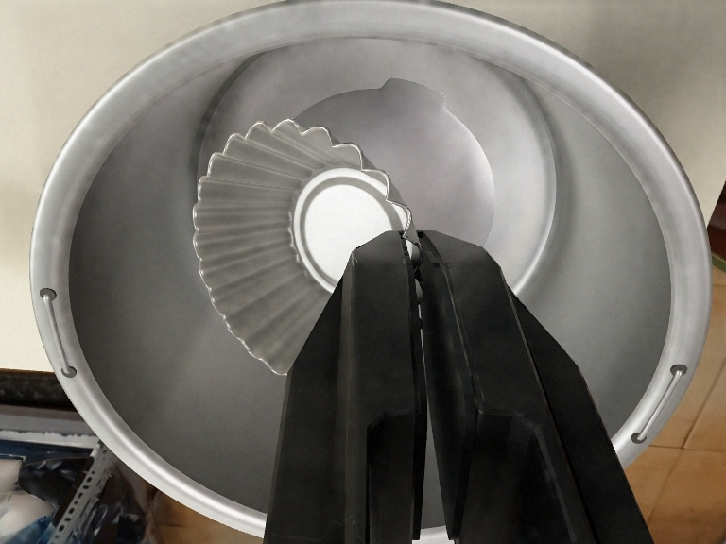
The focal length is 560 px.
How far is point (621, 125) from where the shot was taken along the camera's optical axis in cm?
14.2

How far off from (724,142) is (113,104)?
0.259 meters

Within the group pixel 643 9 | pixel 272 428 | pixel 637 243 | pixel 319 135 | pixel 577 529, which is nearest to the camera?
pixel 577 529

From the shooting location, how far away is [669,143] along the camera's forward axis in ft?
0.859

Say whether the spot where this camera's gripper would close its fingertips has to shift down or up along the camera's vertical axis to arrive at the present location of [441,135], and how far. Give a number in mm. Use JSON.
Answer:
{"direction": "up", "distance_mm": 58}

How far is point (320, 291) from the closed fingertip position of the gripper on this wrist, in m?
0.032

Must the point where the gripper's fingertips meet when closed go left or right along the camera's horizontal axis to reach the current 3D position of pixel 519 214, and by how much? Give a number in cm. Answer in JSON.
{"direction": "right", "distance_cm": 7.0}

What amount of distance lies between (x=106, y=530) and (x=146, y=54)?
1407mm

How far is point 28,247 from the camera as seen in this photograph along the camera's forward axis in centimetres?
30.8

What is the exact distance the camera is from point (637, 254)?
19.2 centimetres

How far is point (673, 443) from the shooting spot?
146.7 centimetres

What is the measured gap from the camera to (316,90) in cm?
25.6

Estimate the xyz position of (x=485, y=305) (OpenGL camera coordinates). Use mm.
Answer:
(15, -4, -68)

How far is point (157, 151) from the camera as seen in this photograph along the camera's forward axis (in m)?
0.215

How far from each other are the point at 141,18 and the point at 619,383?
0.247 m

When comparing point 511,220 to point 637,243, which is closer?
point 637,243

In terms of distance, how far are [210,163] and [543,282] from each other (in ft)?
0.710

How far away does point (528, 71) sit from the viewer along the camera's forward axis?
13.7 cm

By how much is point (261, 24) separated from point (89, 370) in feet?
0.444

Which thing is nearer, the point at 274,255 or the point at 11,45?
the point at 274,255

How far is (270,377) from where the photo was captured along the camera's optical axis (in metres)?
0.294

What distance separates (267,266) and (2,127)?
0.224 metres

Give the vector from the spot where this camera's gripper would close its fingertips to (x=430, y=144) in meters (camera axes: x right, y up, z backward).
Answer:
(0.023, 0.054, -0.158)

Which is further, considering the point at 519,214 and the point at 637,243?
the point at 519,214

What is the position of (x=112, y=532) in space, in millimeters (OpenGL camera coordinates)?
(-616, -639, -1379)

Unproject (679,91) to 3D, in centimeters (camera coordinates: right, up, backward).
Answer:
(14.0, 8.0, -25.0)

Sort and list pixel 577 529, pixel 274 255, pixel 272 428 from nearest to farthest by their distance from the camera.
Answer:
pixel 577 529 → pixel 274 255 → pixel 272 428
